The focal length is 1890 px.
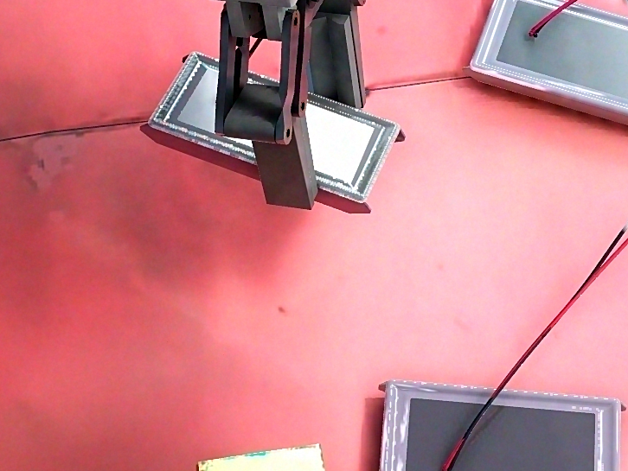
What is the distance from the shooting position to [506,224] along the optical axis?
3.131 ft

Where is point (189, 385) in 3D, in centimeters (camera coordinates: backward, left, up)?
(-91.1, 6.0, -7.2)

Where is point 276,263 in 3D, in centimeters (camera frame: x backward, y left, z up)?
(-94.3, 1.9, -1.4)

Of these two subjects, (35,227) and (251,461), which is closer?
(251,461)

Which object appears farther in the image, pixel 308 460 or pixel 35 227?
pixel 35 227

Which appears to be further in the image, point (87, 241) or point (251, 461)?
point (87, 241)

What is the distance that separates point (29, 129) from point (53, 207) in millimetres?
49

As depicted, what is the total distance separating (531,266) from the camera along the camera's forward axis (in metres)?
0.943

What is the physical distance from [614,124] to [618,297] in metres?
0.100

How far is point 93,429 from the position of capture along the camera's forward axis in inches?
35.44

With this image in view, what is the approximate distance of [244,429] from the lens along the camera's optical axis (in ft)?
2.954

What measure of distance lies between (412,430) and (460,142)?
170 mm

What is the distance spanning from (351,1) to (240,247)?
139 mm

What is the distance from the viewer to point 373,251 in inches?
37.26

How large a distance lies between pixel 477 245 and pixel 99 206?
0.630ft

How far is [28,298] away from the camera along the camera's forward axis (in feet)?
3.060

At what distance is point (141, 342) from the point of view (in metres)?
0.922

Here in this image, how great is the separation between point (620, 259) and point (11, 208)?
0.307 m

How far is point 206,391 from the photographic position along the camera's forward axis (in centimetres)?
91.0

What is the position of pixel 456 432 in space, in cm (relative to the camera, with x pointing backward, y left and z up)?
(-88.5, -6.6, -9.2)

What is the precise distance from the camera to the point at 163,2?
101.7cm
